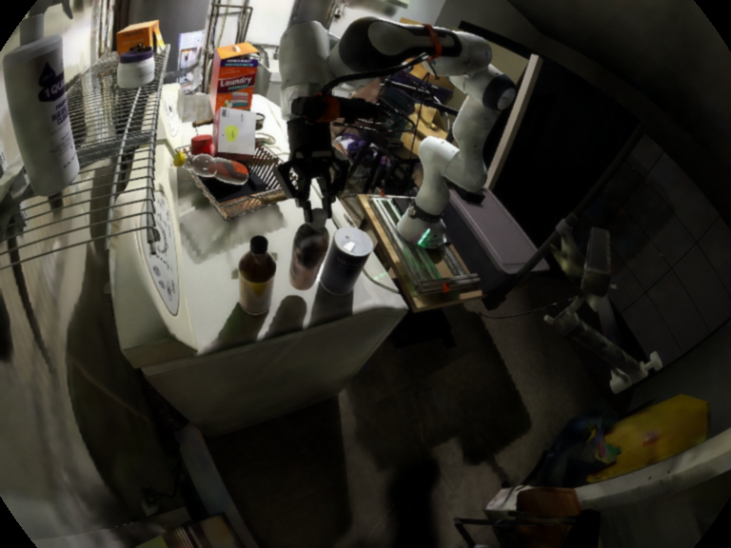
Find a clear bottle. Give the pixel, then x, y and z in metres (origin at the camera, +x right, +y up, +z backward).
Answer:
(234, 170), at (-0.358, 0.282, -0.718)

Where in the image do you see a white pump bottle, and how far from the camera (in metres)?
(50, 167), 0.195 metres

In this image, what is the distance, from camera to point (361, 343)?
86.0cm

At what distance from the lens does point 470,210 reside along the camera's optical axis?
4.088 feet

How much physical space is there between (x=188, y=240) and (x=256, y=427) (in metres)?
0.967

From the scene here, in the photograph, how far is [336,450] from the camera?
1226mm

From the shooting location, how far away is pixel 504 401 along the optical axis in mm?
1696

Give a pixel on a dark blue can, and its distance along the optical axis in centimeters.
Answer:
(350, 261), 58.8 centimeters

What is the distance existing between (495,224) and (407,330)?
29.15 inches

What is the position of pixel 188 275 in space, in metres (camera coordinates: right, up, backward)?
(-0.389, -0.003, -0.570)

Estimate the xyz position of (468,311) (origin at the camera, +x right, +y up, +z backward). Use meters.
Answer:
(0.778, -0.283, -2.117)

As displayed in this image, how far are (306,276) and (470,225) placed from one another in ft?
2.709

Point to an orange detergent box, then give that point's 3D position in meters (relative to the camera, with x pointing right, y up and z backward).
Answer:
(234, 92), at (-0.531, 0.736, -0.958)

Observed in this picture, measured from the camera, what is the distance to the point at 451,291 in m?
1.088

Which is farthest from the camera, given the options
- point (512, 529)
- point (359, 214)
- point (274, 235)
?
point (359, 214)

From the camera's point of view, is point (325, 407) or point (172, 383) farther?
point (325, 407)

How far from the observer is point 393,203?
1279mm

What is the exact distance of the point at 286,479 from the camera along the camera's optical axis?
1061mm

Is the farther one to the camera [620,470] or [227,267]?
[620,470]

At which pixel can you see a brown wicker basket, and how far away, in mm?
(267, 200), 601 mm

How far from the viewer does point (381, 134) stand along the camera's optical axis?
79.85 inches

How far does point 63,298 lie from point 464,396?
192.0 cm
